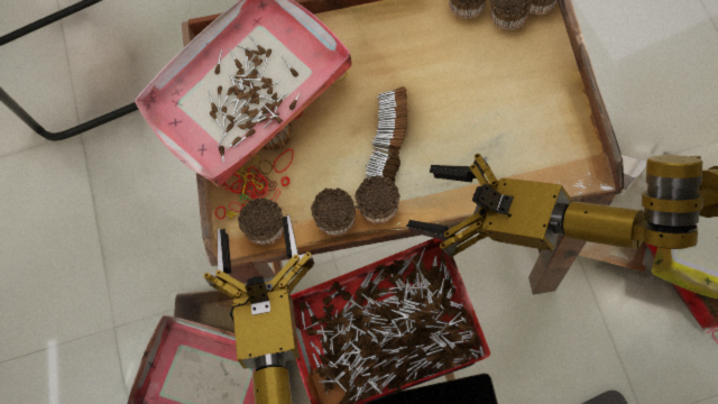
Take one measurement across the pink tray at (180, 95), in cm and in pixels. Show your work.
Actual size ≈ 34.7 cm
Opposite edges: (167, 147), (314, 14)
Apparent size = √((314 - 167)² + (147 - 14)²) = 198 px
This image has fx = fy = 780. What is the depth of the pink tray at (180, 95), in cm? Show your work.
Depth = focal length × actual size / apparent size = 780 × 34.7 / 198 = 136.7 cm
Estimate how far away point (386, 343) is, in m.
1.434
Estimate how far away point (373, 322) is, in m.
1.436
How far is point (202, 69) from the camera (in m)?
1.386
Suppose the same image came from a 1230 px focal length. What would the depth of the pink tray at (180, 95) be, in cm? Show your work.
Depth = focal length × actual size / apparent size = 1230 × 34.7 / 198 = 215.6 cm
